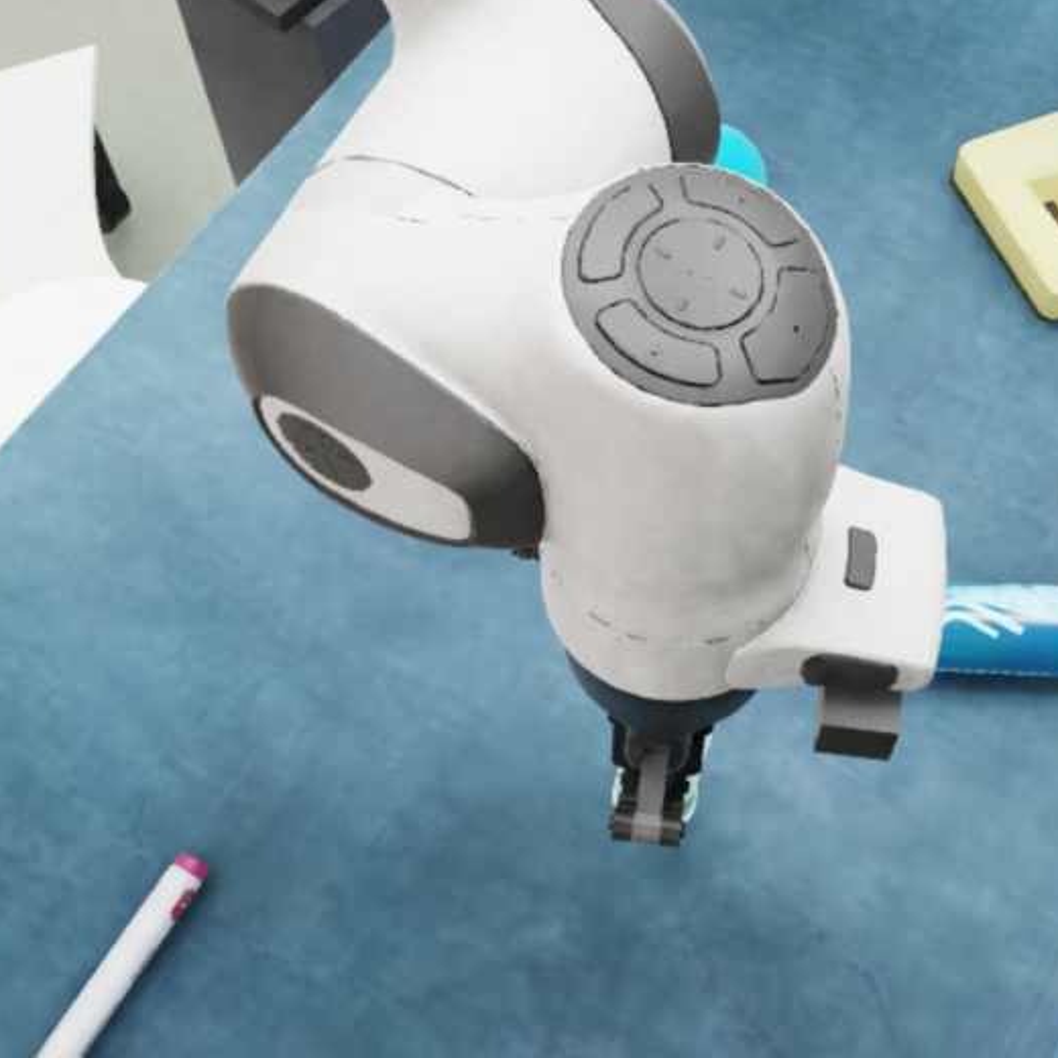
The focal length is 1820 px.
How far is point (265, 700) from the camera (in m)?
0.854
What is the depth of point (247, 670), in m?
0.861
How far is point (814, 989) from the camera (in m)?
0.789
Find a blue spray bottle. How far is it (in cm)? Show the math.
Pixel: (1016, 621)
Edges: (1009, 672), (1013, 584)
Apparent size = √((1013 - 1009)² + (672 - 584)²) = 88 px
Physical size ≈ 4.1 cm
Depth = focal length · physical size / apparent size = 1820 · 4.1 / 88 = 84.8 cm
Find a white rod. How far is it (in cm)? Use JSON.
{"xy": [153, 912], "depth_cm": 78.8}
